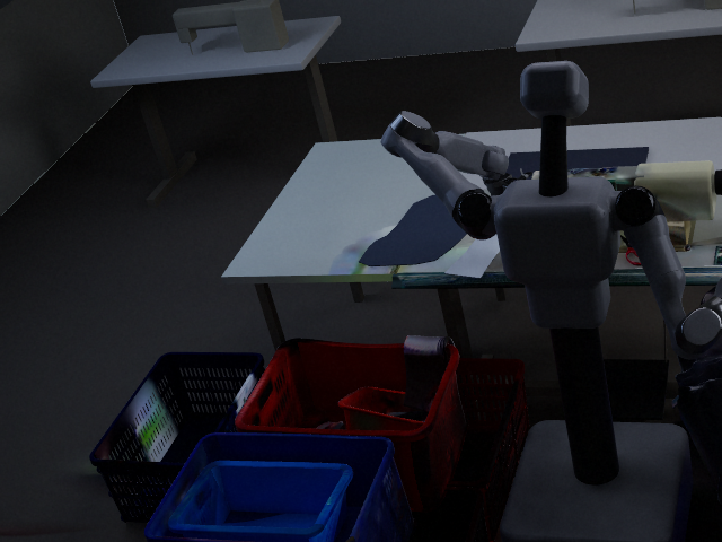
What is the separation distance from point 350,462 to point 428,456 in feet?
0.73

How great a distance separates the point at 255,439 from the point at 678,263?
1321mm

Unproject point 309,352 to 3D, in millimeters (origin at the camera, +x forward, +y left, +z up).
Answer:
(4017, 164, -261)

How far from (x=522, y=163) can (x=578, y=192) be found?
120.5cm

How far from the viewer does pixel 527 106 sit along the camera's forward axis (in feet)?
9.97

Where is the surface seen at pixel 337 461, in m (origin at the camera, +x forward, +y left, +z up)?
(3.584, 0.066, -0.540)

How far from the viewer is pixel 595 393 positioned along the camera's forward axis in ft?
11.24

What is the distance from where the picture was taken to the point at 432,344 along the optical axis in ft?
12.51

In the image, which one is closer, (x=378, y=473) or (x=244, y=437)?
(x=378, y=473)

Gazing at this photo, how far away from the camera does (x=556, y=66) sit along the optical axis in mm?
3006

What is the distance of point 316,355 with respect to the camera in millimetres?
4010

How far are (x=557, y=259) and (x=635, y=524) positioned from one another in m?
0.80

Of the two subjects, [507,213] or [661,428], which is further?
[661,428]

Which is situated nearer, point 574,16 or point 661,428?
point 661,428

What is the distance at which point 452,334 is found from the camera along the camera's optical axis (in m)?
4.23

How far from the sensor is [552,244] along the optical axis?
3.15 m

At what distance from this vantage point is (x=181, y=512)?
3.48 metres
